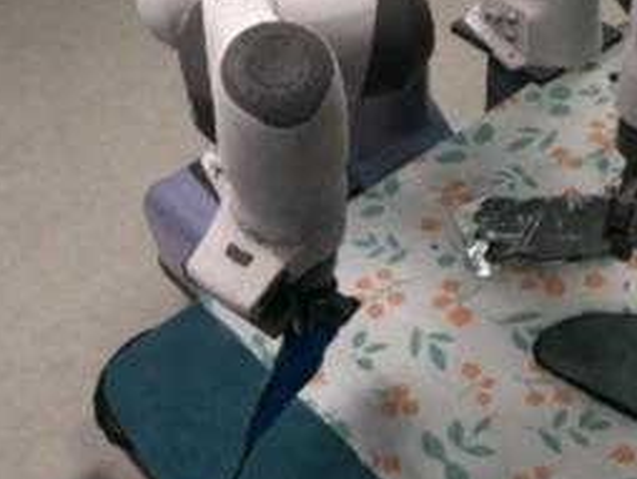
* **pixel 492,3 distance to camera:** 136.2 centimeters.
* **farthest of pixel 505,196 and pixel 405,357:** Pixel 505,196.
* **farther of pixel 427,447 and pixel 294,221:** Pixel 427,447.
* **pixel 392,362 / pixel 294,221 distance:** 45.6 centimeters.
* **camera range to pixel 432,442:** 93.5 centimeters.
